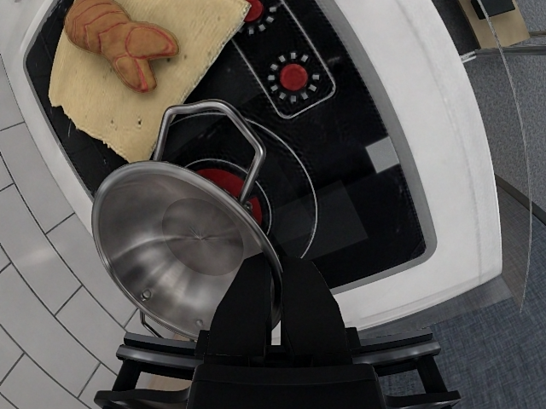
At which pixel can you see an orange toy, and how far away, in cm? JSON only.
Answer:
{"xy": [130, 38], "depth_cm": 8.5}

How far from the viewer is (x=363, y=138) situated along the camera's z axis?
0.355 ft

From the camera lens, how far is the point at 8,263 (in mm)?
107

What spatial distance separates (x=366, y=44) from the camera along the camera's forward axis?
0.304 ft

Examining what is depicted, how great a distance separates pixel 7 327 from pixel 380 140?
24.6 centimetres

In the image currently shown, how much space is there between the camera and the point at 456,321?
19.0 cm

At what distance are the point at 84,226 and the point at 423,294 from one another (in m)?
0.266

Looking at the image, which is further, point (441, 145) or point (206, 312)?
point (206, 312)

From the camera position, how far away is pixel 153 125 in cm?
11.6

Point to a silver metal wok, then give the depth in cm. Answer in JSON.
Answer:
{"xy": [142, 236], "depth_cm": 12.9}

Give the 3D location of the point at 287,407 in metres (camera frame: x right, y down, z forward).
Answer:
(0.002, 0.027, 0.027)

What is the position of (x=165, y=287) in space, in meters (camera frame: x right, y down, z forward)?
(-0.063, 0.049, 0.137)

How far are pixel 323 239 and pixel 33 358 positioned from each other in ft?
0.678

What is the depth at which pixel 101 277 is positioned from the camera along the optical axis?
0.175 m

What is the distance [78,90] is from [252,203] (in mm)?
128

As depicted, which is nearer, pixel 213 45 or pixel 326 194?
pixel 213 45

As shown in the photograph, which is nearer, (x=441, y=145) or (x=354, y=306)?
(x=441, y=145)

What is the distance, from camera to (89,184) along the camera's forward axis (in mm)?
151

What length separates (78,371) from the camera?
0.119m
